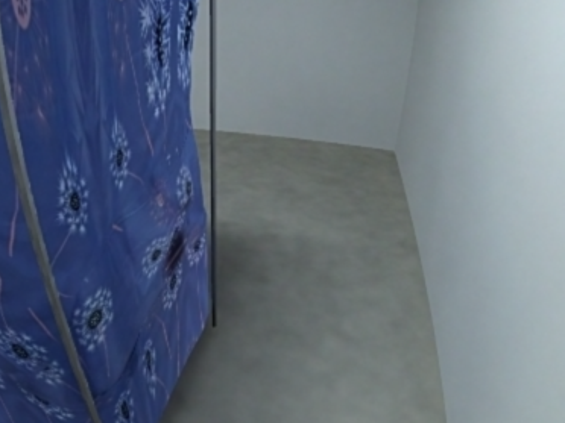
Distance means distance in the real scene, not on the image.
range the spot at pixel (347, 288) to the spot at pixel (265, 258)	0.56 metres.
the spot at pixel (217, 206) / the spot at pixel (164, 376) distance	1.83 metres.
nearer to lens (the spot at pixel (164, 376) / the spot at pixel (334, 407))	The spot at pixel (164, 376).
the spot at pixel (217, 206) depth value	3.44 metres.
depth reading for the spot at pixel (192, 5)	1.39 metres.
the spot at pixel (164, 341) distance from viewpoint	1.69 metres.
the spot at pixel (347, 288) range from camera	2.78 metres.
